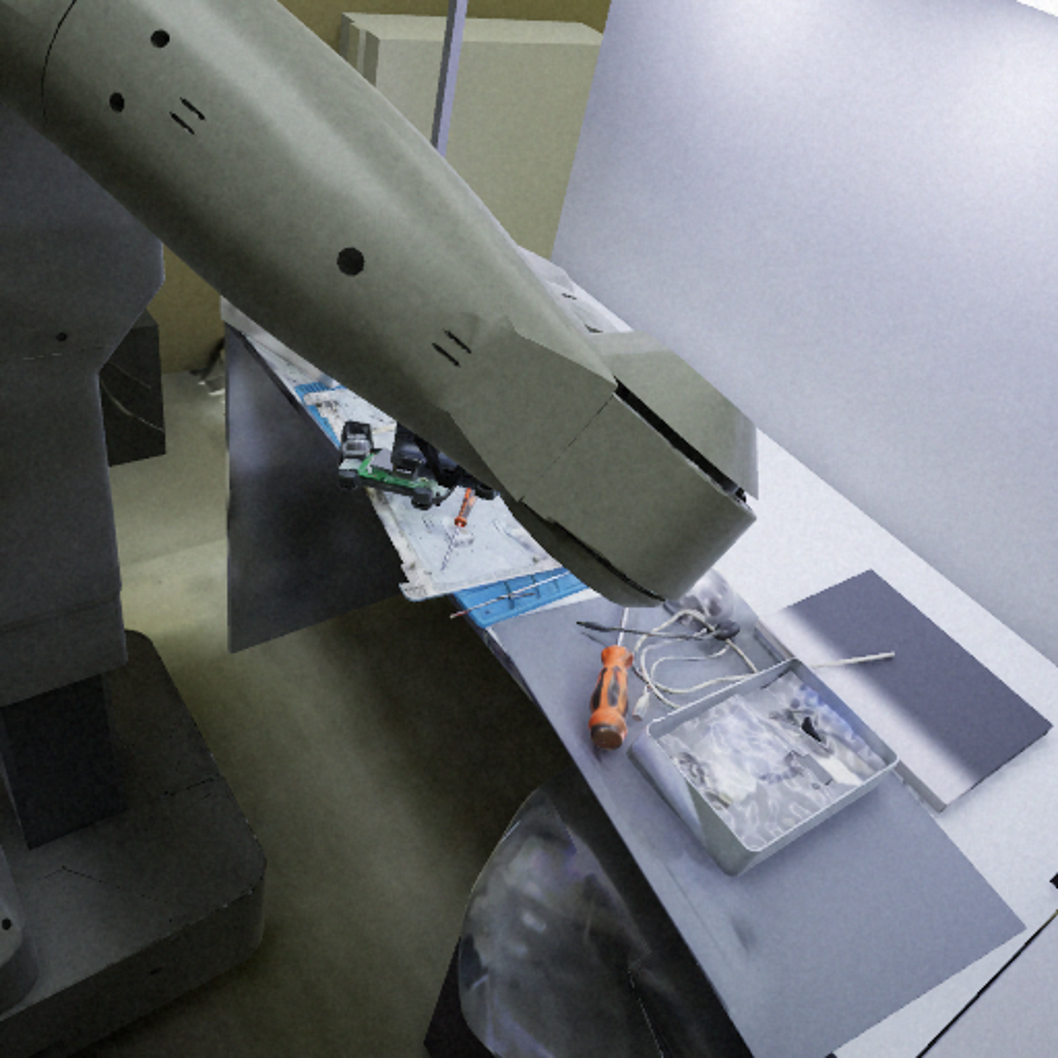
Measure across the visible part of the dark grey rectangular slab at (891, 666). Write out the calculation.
Real size ≈ 25.8 cm
Endpoints: (817, 593), (997, 770)
Size in the image = √((997 − 817)² + (770 − 593)²) = 252 px
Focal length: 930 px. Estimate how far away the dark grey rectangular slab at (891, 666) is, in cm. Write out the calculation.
Distance from the camera = focal length × real size / size in the image = 930 × 25.8 / 252 = 95.2 cm
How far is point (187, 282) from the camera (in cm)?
224.0
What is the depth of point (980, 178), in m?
1.014
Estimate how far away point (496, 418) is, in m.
0.378
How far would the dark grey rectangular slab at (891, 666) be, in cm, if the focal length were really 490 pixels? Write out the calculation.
Distance from the camera = focal length × real size / size in the image = 490 × 25.8 / 252 = 50.2 cm
